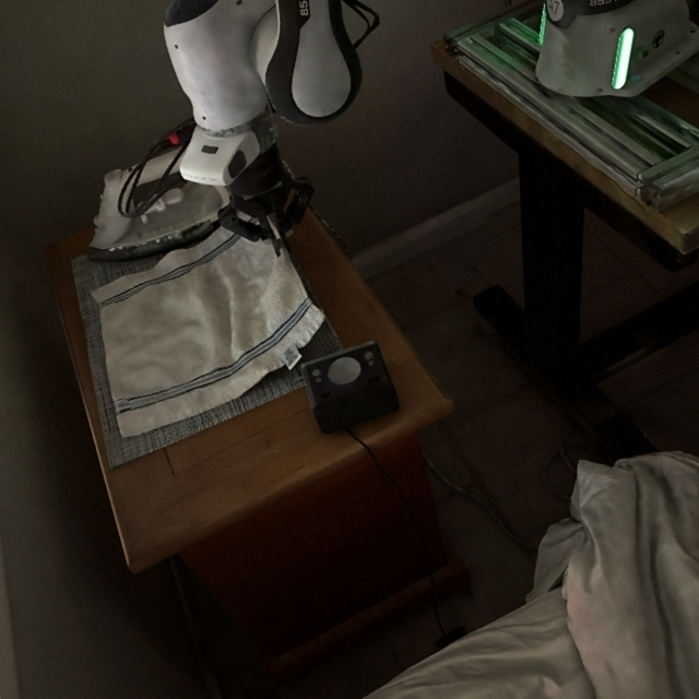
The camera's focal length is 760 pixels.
From where the picture was taken, the white striped cloth towel seen at <196, 326> is about 106.7 cm away.
In this photo, of the black box seen at <339, 397> and the spot at pixel <190, 622>, the one closer to the camera is the black box seen at <339, 397>.
The spot at pixel <264, 525> and the black box seen at <339, 397> sit about 24.1 cm from each other.
Comparing the spot at pixel <264, 525> and the spot at pixel <500, 26>, the smaller distance from the camera belongs to the spot at pixel <264, 525>.
